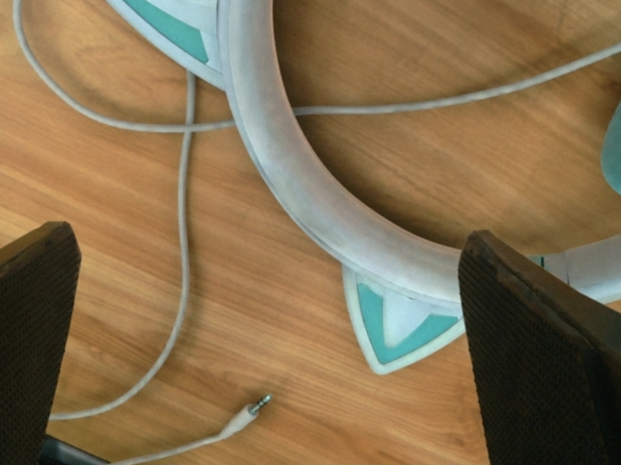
- What is the distance between the camera and the white headphone cable seen at (191, 95)?
- Around 27.1 centimetres.
- Is the camera closer to point (535, 1) than to point (84, 201)?
- Yes.
- Give the depth of point (145, 55) relative to the camera.
- Around 27.0 centimetres.
- From where this photo was taken, how far away is point (383, 255)?
- Around 26.3 centimetres.
- Which one is closer to the lens, point (173, 302) or point (543, 124), in this image?
- Point (543, 124).
- Please report the distance between the lens and point (450, 81).
- Around 26.6 centimetres.
- what's the real distance point (450, 81) to the white headphone cable seen at (191, 95)
- Around 9.1 centimetres.
